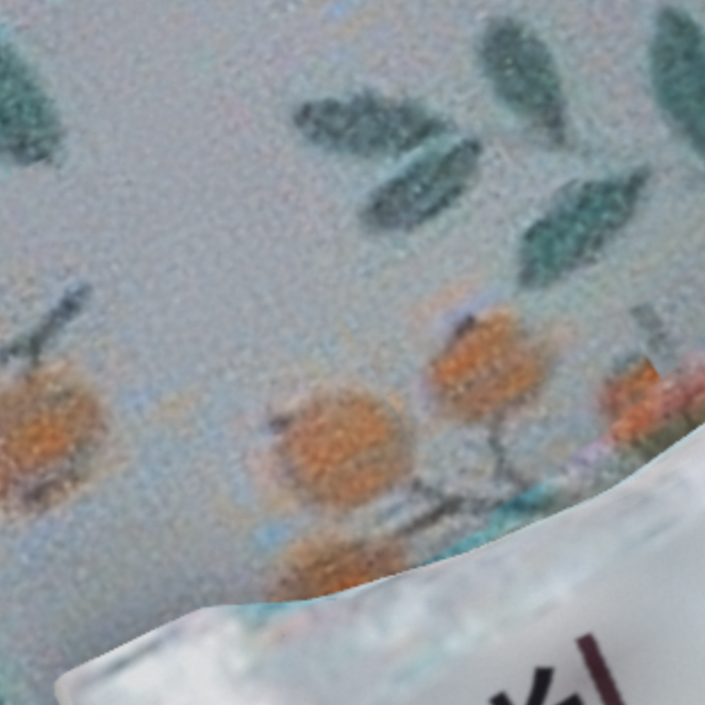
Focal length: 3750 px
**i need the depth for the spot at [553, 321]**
About 24.3 in.

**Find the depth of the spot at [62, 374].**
About 24.6 in.

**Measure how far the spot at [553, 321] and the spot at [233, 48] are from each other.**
About 3.0 in.

